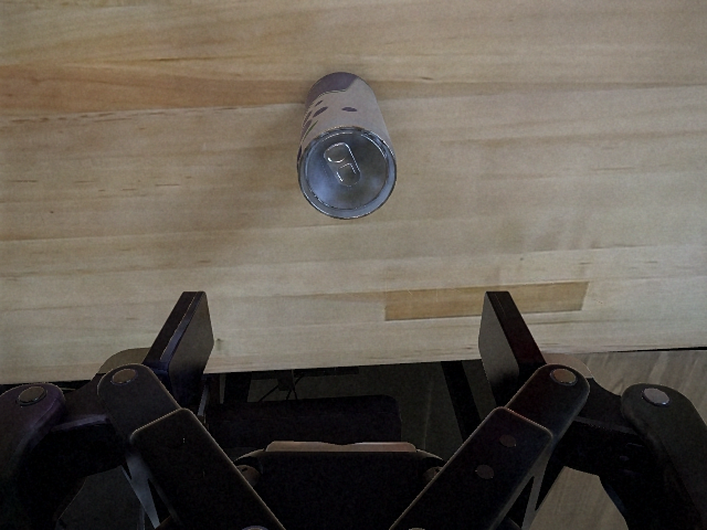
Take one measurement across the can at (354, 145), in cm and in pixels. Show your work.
True size ≈ 4.8 cm
Opposite edges: (299, 145), (392, 145)
Size in pixels = 392 − 299 = 93 px
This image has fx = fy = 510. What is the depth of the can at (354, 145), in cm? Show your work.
Depth = focal length × true size ÷ size in pixels = 510 × 4.8 ÷ 93 = 26.3 cm
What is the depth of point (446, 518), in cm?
8.0
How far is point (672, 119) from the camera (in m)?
0.390
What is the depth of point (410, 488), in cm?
9.3
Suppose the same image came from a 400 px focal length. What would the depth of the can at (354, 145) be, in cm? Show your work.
Depth = focal length × true size ÷ size in pixels = 400 × 4.8 ÷ 93 = 20.6 cm
